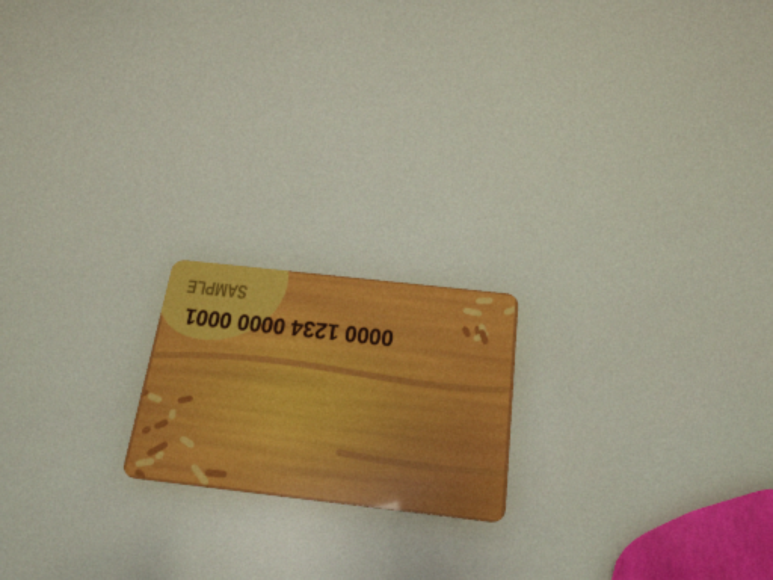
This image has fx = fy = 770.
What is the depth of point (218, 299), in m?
0.19
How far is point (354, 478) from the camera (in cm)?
17.4
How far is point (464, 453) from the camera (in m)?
0.18
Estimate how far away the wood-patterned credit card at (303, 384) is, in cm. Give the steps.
Real span: about 8.7 cm
Edge pixels: (148, 366), (511, 409)
Apparent span = sqrt((511 - 148)^2 + (409 - 366)^2) = 366 px
Distance from the camera = focal length * real span / apparent span = 770 * 8.7 / 366 = 18.3 cm
